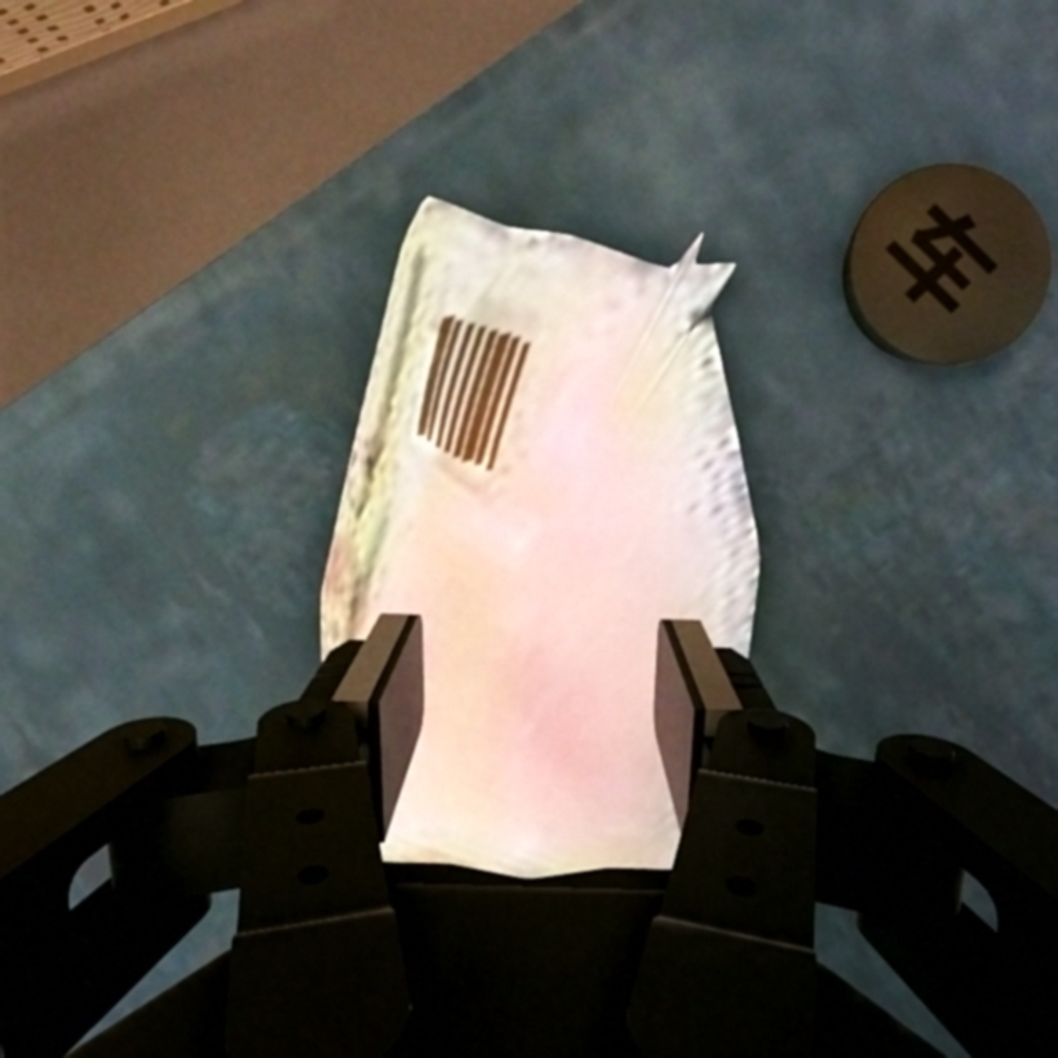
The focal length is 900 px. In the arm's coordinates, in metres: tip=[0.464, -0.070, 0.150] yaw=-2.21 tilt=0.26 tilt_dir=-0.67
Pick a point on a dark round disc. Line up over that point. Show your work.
Dark round disc: pixel (967, 284)
Where the gripper would land: (540, 631)
Offset right in the picture ≈ 0.111 m
Offset up in the picture ≈ 0.091 m
Picture right, in the arm's axes = (cos(yaw), sin(yaw)) = (cos(-2.21), sin(-2.21)) = (-0.597, -0.803)
Picture up, in the arm's axes = (-sin(yaw), cos(yaw)) = (0.803, -0.597)
Move = offset right × picture right + offset up × picture up = 0.111 × (-0.597, -0.803) + 0.091 × (0.803, -0.597) = (0.007, -0.143) m
New position = tip + move = (0.464, -0.070) + (0.007, -0.143) = (0.471, -0.213) m
Length of the move = √(0.007² + (-0.143)²) = 0.143 m
Lined up to begin with (within 0.02 m)? 0.143 ≥ 0.02, so no
